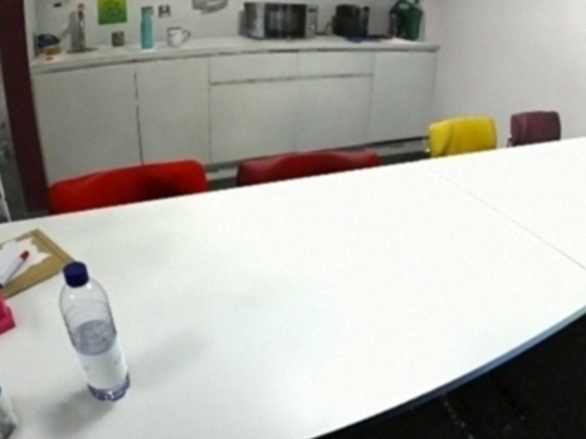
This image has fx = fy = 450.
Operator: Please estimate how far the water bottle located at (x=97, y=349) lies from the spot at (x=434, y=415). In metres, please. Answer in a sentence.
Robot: I'd say 1.24 meters.
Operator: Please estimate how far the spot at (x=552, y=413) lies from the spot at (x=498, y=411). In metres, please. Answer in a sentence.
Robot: I'd say 0.22 meters.
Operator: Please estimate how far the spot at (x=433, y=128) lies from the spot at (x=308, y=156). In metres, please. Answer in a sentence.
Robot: I'd say 0.66 meters.
